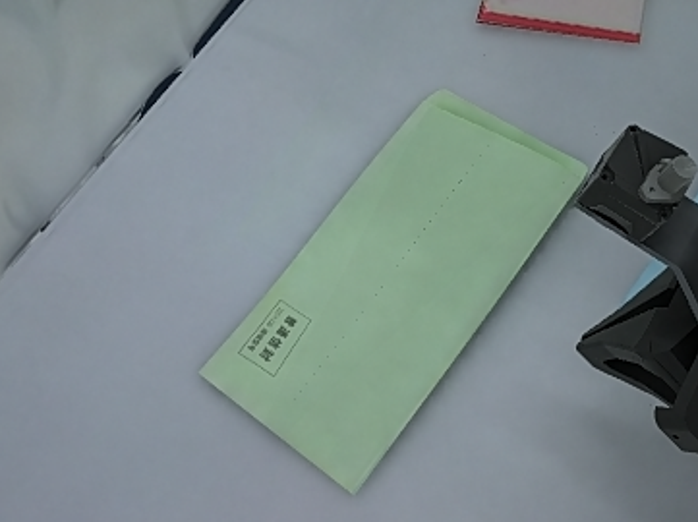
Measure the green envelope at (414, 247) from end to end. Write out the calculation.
Physical size ≈ 23.2 cm
Opposite edges: (276, 433), (508, 123)
Apparent size = √((508 − 276)² + (433 − 123)²) = 387 px
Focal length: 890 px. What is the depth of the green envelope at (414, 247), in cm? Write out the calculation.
Distance from the camera = focal length × physical size / apparent size = 890 × 23.2 / 387 = 53.4 cm
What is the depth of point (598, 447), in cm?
44.2
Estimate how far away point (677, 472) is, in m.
0.431
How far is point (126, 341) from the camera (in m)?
0.504
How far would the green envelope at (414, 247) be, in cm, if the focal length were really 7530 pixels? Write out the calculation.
Distance from the camera = focal length × physical size / apparent size = 7530 × 23.2 / 387 = 451.4 cm
